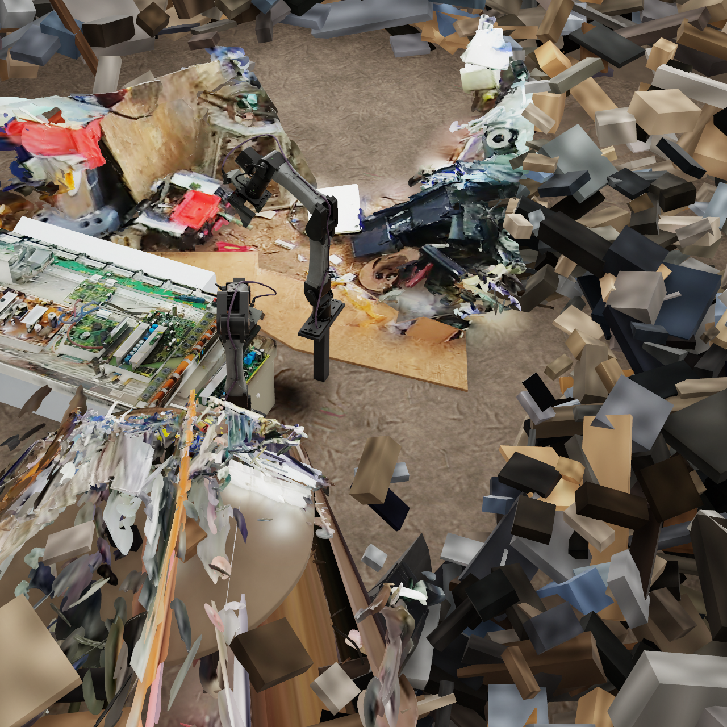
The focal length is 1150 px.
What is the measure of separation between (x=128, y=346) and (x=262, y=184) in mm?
667

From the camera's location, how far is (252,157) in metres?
3.644

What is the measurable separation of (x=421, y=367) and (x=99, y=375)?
114.6 centimetres

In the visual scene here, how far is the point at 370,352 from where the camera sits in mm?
4166

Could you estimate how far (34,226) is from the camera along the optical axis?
417.0 cm

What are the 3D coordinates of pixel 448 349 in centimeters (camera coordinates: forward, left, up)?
(418.8, -31.1, 5.1)

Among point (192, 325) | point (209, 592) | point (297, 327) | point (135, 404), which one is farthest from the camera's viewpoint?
point (297, 327)

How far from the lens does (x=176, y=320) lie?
380.4 centimetres

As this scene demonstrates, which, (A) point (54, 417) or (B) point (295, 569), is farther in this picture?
(A) point (54, 417)

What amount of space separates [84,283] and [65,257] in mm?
165

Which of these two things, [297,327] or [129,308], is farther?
[297,327]

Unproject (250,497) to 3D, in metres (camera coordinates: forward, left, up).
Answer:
(3.039, 0.299, -0.353)

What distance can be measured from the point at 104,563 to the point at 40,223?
1.742 metres

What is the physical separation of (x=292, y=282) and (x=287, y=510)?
1.622m

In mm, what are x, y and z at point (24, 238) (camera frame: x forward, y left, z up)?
(4090, 1204, 442)

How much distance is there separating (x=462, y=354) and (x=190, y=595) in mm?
1683

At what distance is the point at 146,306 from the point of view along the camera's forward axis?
152.43 inches

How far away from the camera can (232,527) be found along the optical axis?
116.52 inches

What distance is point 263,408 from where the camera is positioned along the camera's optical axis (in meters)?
3.887

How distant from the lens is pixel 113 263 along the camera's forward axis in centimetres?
399.5

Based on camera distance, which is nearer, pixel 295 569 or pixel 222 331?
pixel 295 569

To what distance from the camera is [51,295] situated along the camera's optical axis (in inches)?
153.43

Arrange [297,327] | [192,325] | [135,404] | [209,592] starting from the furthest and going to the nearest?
[297,327] → [192,325] → [135,404] → [209,592]
